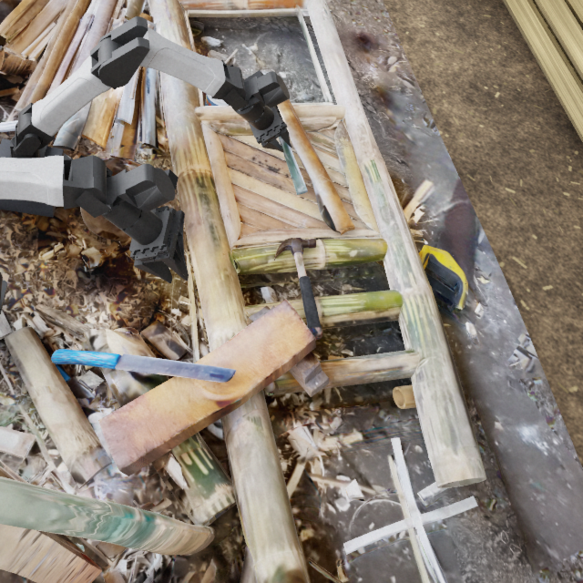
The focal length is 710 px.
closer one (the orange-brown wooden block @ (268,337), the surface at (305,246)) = The orange-brown wooden block @ (268,337).
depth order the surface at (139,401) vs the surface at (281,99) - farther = The surface at (281,99).
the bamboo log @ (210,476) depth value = 1.4m.
